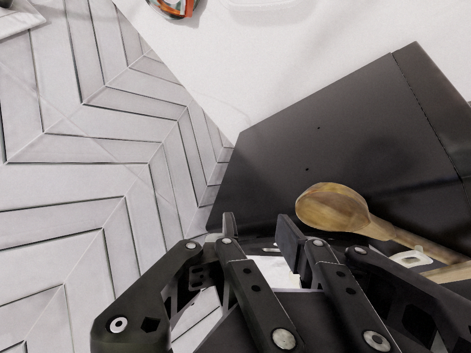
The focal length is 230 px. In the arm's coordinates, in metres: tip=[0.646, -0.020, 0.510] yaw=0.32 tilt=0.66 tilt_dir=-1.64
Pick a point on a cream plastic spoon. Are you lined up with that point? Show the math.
Cream plastic spoon: pixel (425, 260)
Going straight down, the gripper lands at: (293, 33)
Gap right in the picture ≈ 0.178 m
Gap up in the picture ≈ -0.077 m
Picture right, in the arm's axes = (cos(yaw), sin(yaw)) = (cos(0.32), sin(0.32)) = (0.949, 0.315)
Picture up, in the arm's axes = (-sin(yaw), cos(yaw)) = (-0.315, 0.949)
Move = gap right × picture right + gap up × picture up = 0.178 × (0.949, 0.315) + (-0.077) × (-0.315, 0.949) = (0.193, -0.017) m
Goal = tip + move = (0.646, -0.020) + (0.193, -0.017) = (0.839, -0.037) m
Length of the move = √(0.193² + (-0.017)²) = 0.194 m
Lined up (within 0.02 m)? 0.194 ≥ 0.02, so no
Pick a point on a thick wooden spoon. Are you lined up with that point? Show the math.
Thick wooden spoon: pixel (327, 209)
Going straight down, the gripper lands at: (293, 33)
Gap right in the picture ≈ 0.086 m
Gap up in the picture ≈ -0.081 m
Picture right, in the arm's axes = (cos(yaw), sin(yaw)) = (cos(0.32), sin(0.32)) = (0.949, 0.315)
Picture up, in the arm's axes = (-sin(yaw), cos(yaw)) = (-0.315, 0.949)
Move = gap right × picture right + gap up × picture up = 0.086 × (0.949, 0.315) + (-0.081) × (-0.315, 0.949) = (0.107, -0.050) m
Goal = tip + move = (0.646, -0.020) + (0.107, -0.050) = (0.753, -0.070) m
Length of the move = √(0.107² + (-0.050)²) = 0.118 m
Lined up (within 0.02 m)? 0.118 ≥ 0.02, so no
